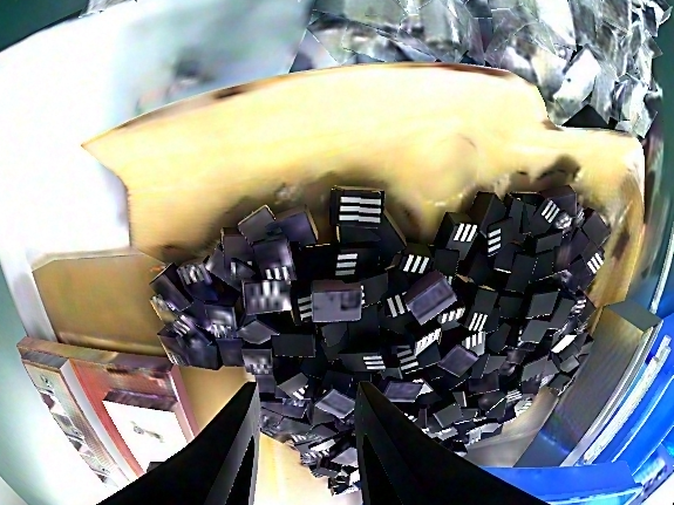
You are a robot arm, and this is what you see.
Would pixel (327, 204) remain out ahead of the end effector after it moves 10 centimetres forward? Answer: No
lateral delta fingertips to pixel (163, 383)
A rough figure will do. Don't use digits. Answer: Seven centimetres to the left
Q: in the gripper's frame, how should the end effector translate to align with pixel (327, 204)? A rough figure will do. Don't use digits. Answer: One centimetre to the right, four centimetres up
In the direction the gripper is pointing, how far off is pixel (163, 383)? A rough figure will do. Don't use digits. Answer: Four centimetres
